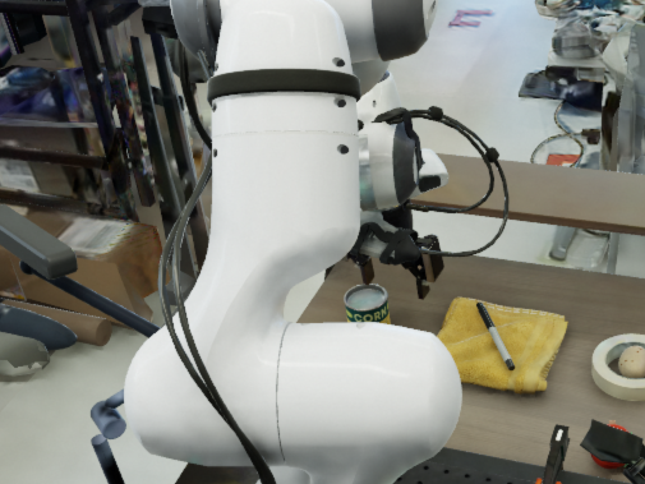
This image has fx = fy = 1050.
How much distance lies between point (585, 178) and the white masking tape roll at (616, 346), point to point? Looks like 0.30 meters.
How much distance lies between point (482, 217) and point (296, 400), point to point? Looks like 2.39 meters.
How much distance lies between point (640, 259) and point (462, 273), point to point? Looks like 1.31 meters.
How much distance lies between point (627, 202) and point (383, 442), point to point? Looks like 0.92 meters.
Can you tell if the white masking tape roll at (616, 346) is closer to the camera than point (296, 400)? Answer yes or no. No.
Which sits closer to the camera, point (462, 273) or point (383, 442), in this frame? Should be point (383, 442).
